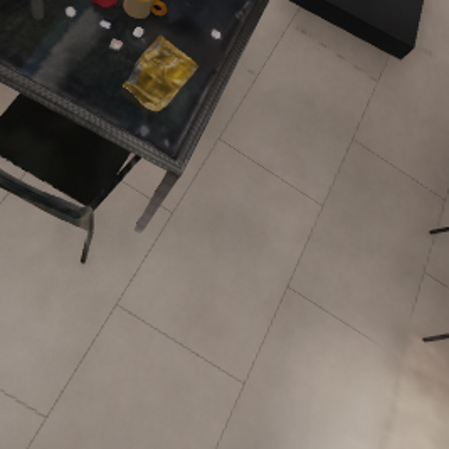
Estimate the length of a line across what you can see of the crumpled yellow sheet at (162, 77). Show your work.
Actual size: about 15.3 cm
Edges: (139, 58), (178, 91)
Apparent size = sqrt((178 - 139)^2 + (91 - 58)^2) = 51 px
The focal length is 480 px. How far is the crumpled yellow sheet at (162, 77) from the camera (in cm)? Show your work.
Distance from the camera = focal length * actual size / apparent size = 480 * 15.3 / 51 = 144.0 cm
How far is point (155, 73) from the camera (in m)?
1.468
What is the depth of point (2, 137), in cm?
156.1
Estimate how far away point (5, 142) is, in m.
1.558
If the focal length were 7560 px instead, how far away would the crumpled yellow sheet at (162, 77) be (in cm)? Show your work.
Distance from the camera = focal length * actual size / apparent size = 7560 * 15.3 / 51 = 2268.0 cm
